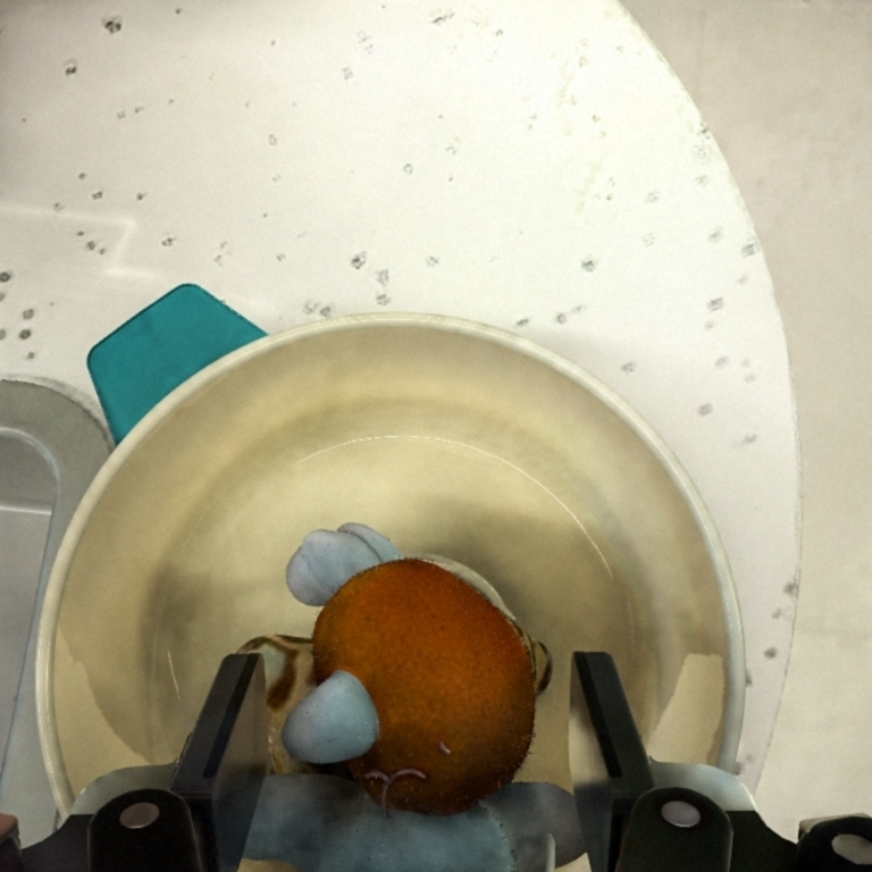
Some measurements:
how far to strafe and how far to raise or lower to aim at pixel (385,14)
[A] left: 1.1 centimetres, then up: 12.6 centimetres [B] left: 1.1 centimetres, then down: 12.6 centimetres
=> [A] left: 1.1 centimetres, then up: 12.6 centimetres
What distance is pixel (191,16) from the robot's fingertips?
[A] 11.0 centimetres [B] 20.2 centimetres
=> [B] 20.2 centimetres
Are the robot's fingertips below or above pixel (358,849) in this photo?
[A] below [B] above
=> [B] above
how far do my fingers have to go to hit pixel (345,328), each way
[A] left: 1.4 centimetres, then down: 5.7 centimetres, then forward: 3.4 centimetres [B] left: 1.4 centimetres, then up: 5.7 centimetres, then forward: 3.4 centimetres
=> [B] left: 1.4 centimetres, then up: 5.7 centimetres, then forward: 3.4 centimetres
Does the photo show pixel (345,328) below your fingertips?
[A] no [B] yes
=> [A] no
